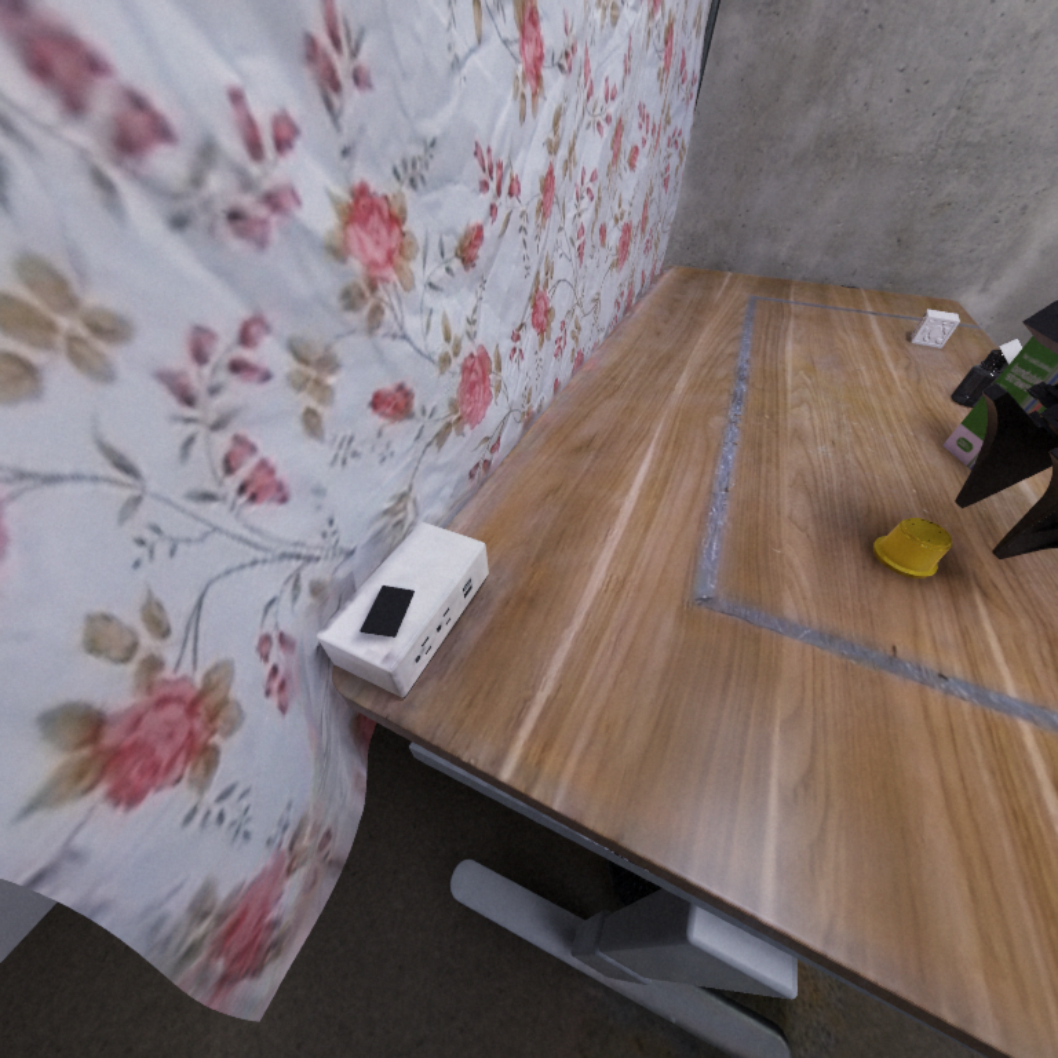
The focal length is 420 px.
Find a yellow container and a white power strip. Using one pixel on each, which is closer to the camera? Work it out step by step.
Yellow container: at (905, 540), depth ≈ 41.7 cm
White power strip: at (391, 612), depth ≈ 32.9 cm
Depths: 32.9 < 41.7
Closer to the camera: white power strip
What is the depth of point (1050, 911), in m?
0.248
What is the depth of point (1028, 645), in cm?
37.4
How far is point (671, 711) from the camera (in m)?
0.327
